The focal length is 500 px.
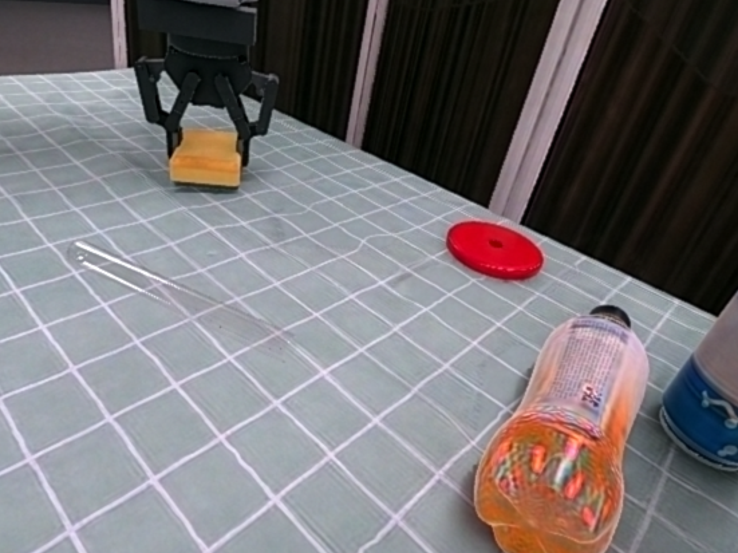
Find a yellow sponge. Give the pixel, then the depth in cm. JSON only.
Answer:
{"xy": [212, 149], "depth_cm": 51.8}

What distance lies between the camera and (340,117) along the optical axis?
3.658 ft

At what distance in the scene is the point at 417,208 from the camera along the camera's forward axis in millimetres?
569

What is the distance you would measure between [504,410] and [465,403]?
26 millimetres

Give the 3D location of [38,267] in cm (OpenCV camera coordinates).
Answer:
(-24.8, -0.7, 36.7)

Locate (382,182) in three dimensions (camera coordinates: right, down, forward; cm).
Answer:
(1.6, -11.7, 61.4)

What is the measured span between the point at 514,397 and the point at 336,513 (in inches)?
5.98

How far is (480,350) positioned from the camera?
1.244 ft

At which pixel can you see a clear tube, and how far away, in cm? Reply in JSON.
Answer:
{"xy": [89, 259], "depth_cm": 35.7}

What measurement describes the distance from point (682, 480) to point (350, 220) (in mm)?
345

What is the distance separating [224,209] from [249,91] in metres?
0.597

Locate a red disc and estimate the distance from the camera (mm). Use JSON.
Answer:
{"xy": [497, 243], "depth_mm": 508}

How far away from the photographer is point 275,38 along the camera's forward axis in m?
0.952

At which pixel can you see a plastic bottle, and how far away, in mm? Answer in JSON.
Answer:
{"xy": [559, 467], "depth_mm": 227}

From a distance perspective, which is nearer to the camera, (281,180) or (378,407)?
(378,407)

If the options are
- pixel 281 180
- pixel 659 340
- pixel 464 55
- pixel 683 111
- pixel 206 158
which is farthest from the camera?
pixel 464 55

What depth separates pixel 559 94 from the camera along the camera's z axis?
66.6 cm

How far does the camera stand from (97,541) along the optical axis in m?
0.221

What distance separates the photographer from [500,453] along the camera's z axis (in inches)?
9.53

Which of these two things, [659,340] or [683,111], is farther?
[683,111]

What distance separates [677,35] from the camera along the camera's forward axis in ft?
2.064
